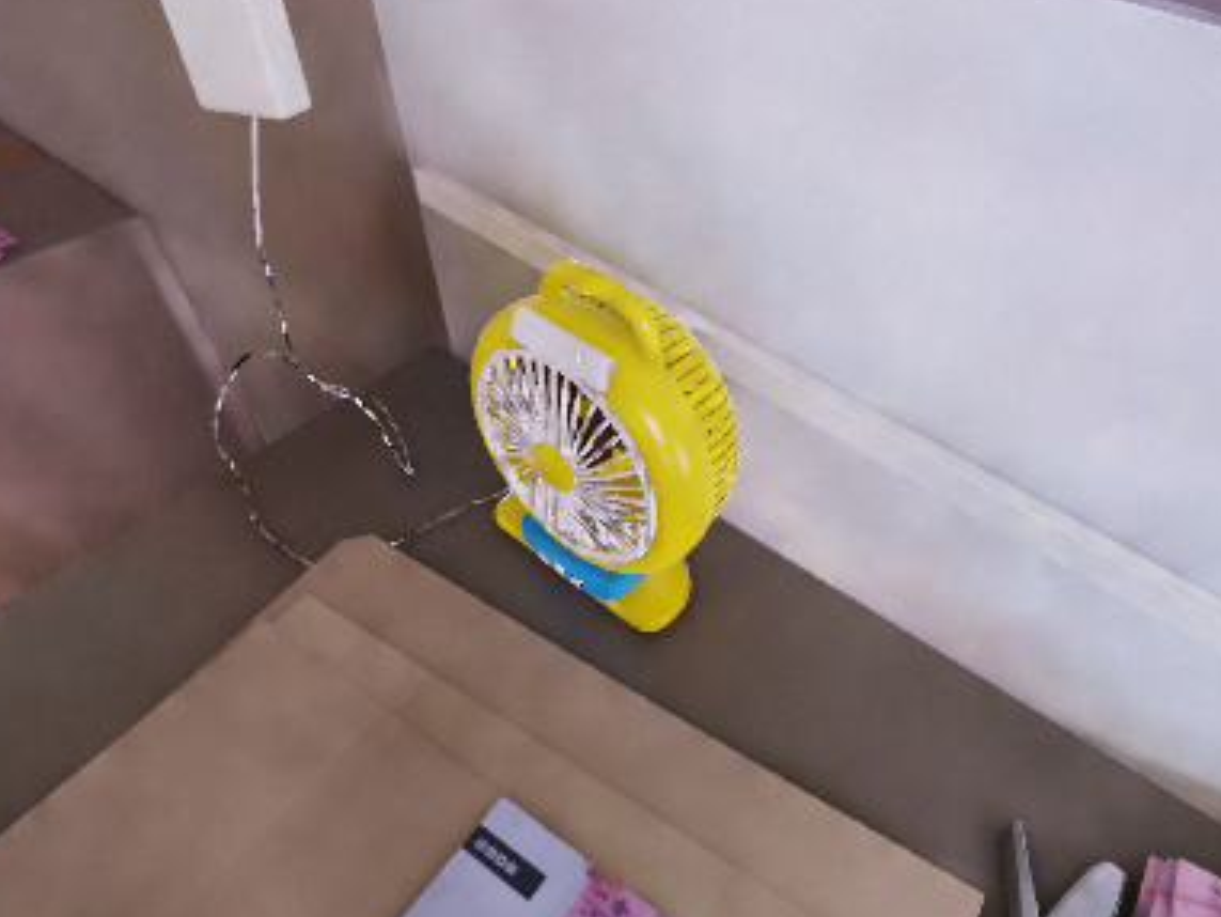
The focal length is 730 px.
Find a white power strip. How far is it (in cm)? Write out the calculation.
Location: (209, 30)
Edges: (183, 58), (287, 29)
Apparent size = sqrt((287 - 183)**2 + (58 - 29)**2) = 108 px
True size ~ 7.6 cm
Depth = focal length * true size / apparent size = 730 * 7.6 / 108 = 51.4 cm
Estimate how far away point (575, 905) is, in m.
0.50
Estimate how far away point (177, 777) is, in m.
0.54
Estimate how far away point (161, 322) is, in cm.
116.2
